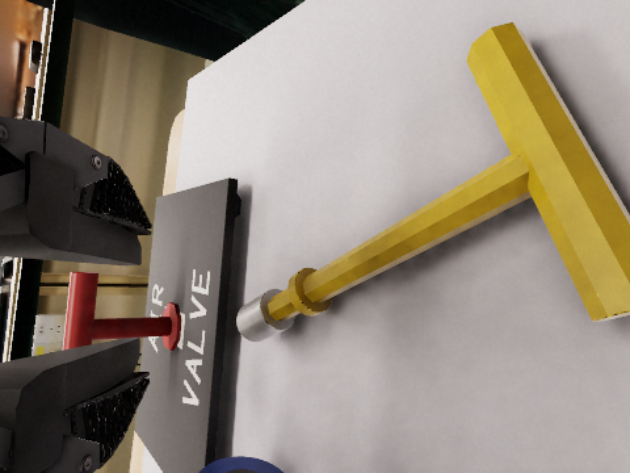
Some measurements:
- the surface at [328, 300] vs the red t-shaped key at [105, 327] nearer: surface at [328, 300]
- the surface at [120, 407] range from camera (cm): 14.9
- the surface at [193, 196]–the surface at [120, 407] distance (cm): 14.3
